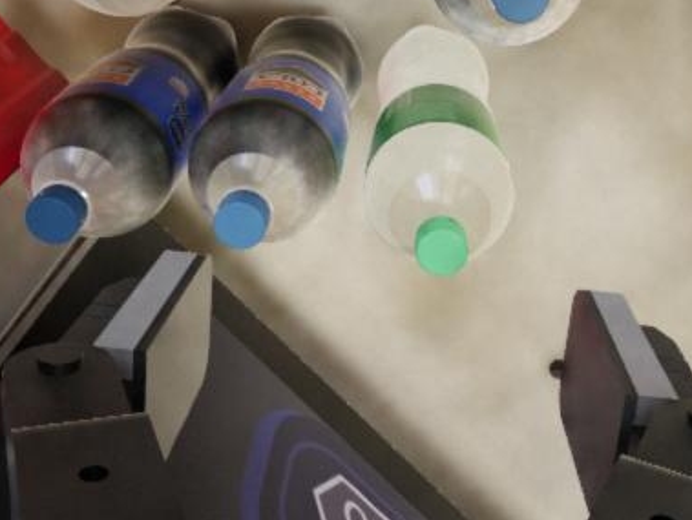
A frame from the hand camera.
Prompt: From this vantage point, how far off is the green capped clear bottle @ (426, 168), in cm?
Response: 56.2 cm or so.

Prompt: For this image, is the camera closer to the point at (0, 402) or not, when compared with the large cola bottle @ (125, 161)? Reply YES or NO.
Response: YES

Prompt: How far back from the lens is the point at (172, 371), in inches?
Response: The depth is 5.4 in.

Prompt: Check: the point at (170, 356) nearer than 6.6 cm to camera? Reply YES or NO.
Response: NO

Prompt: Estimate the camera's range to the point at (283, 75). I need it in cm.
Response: I'd say 63.7 cm.

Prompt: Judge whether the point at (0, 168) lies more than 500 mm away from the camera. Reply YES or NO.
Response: YES

